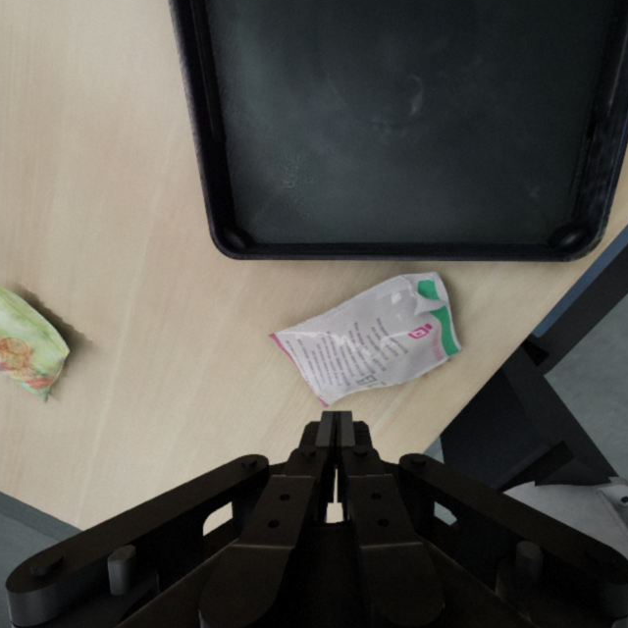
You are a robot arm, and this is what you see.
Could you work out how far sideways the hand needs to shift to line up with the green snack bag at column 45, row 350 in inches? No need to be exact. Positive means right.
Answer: -12
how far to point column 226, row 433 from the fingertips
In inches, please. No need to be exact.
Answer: 11
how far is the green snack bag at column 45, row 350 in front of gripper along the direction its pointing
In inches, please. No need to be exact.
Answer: 8
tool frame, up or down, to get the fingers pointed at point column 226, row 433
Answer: down
